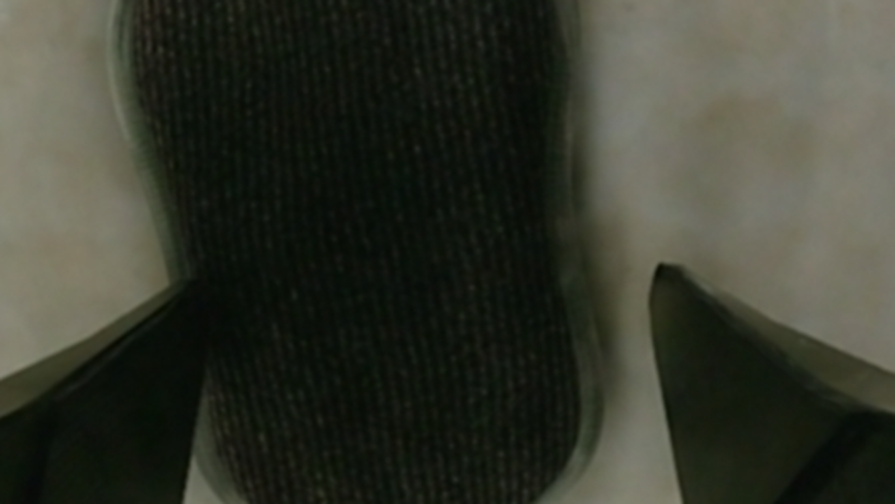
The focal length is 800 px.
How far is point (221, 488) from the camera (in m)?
0.174
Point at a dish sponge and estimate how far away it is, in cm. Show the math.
Pixel: (321, 218)
Opposite edges: (153, 219), (572, 124)
Apparent size = sqrt((572 - 153)^2 + (219 - 124)^2) = 430 px
True size: about 8.6 cm
Distance from the camera = focal length * true size / apparent size = 800 * 8.6 / 430 = 16.0 cm
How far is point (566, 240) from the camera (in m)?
0.160
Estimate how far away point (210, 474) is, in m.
0.173
